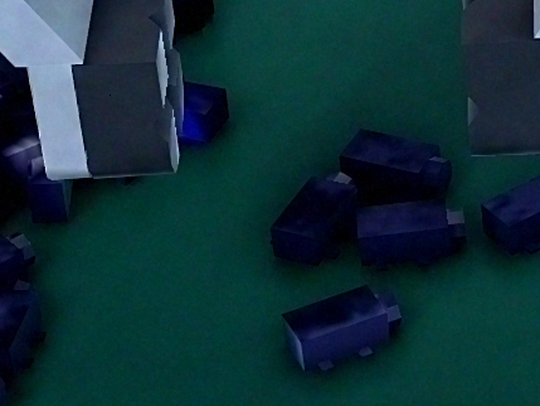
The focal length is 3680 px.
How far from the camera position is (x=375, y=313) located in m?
0.433

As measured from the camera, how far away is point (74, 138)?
0.412m

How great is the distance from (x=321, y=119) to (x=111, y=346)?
0.162 feet

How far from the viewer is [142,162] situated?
0.414 metres

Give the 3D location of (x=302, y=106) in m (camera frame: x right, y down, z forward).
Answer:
(0.004, -0.012, 0.475)

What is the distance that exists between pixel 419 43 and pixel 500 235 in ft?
0.150

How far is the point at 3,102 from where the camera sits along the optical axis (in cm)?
46.7

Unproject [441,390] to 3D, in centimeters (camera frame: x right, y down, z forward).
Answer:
(2.0, 2.2, 42.7)

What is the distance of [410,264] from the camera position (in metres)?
0.447

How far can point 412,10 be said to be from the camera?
19.28 inches

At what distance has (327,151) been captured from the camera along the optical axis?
467 millimetres

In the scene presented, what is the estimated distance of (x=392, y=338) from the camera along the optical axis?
1.430ft

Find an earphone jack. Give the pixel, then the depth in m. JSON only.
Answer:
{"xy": [334, 341], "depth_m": 0.432}
